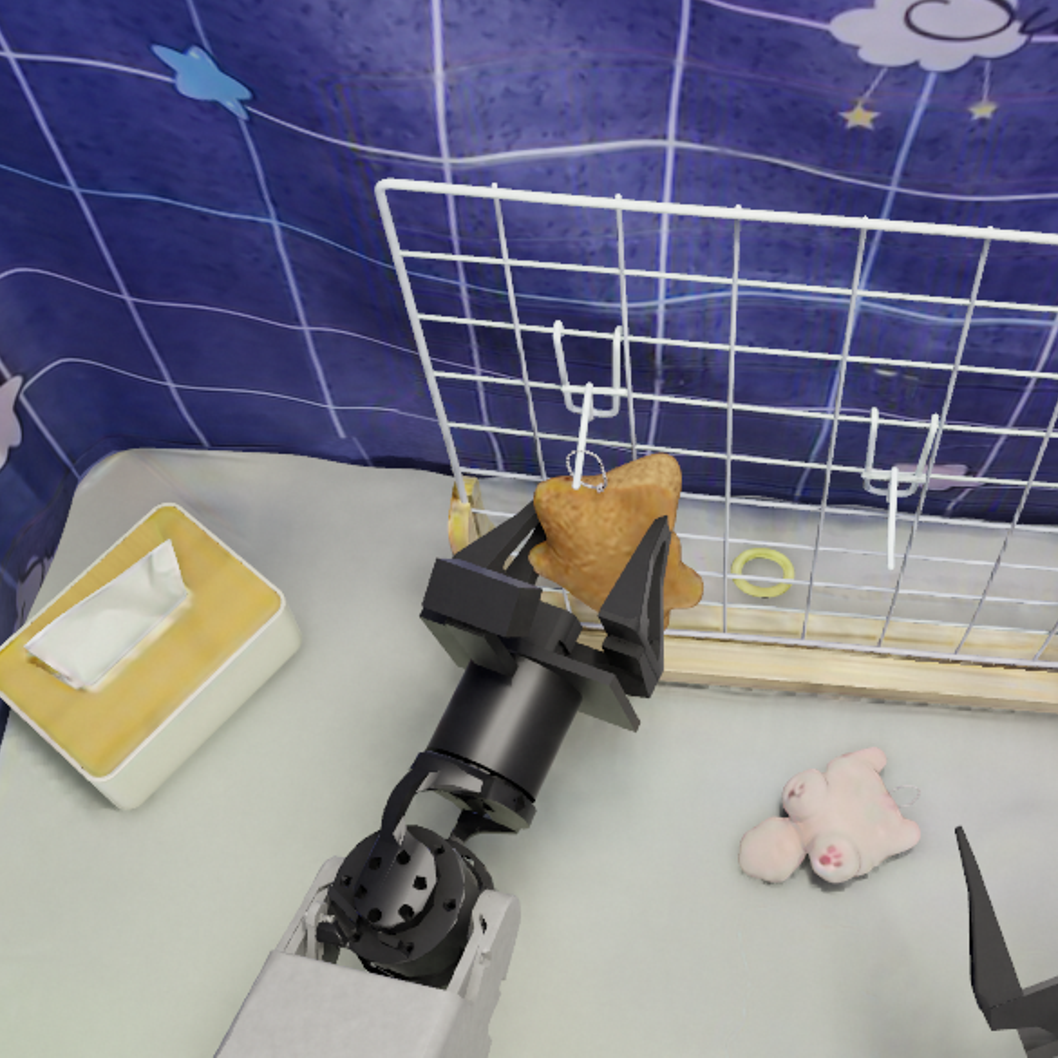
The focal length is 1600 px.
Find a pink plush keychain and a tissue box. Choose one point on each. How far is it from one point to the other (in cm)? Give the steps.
Pink plush keychain: at (852, 800), depth ≈ 99.1 cm
Tissue box: at (129, 713), depth ≈ 98.4 cm
Offset across the image ≈ 45.0 cm
Depth offset = 99.1 - 98.4 = 0.7 cm
Straight-line distance = sqrt(offset across the image^2 + depth offset^2) = sqrt(45.0^2 + 0.7^2) = 45.0 cm
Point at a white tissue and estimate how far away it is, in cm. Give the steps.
Pixel: (111, 608)
Edge pixels: (54, 668), (178, 564)
Size in the image = sqrt((178 - 54)^2 + (668 - 564)^2) = 162 px
Real size ≈ 9.7 cm
Depth = focal length * real size / size in the image = 1600 * 9.7 / 162 = 95.8 cm
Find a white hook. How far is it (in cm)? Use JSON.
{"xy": [581, 445], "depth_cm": 74.5}
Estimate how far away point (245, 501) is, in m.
1.12
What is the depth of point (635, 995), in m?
0.97
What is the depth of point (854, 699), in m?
1.06
